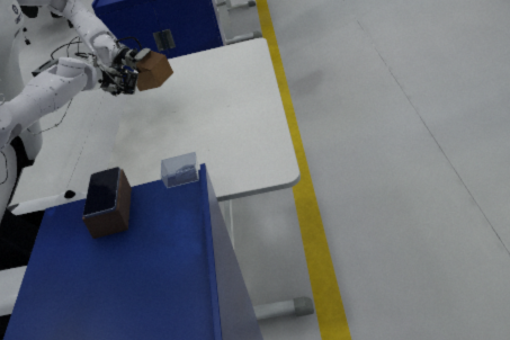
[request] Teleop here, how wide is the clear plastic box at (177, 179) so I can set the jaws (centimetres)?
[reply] ~9.3 cm
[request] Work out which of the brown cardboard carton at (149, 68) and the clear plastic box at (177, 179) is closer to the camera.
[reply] the clear plastic box
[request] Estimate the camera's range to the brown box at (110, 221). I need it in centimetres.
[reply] ~107.9 cm
